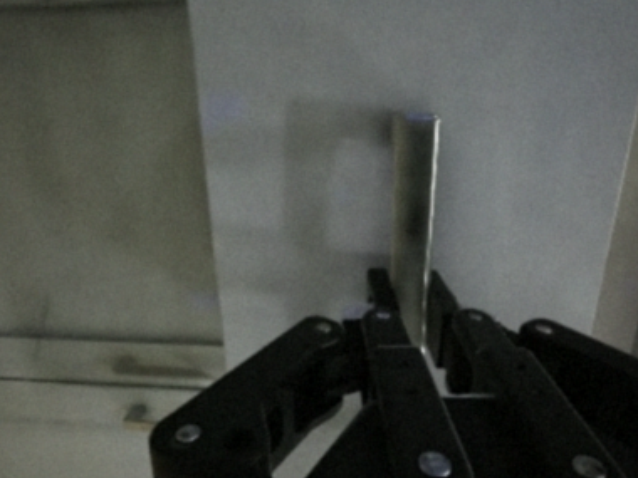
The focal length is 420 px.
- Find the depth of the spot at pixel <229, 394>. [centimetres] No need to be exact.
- 9 centimetres.
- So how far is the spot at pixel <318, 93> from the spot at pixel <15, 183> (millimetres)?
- 440 millimetres.
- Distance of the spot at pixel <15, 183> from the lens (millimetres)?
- 454 millimetres.
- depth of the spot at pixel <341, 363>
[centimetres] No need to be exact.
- 12 centimetres.
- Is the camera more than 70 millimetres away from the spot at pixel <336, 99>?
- Yes.
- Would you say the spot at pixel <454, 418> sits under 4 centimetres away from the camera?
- No.
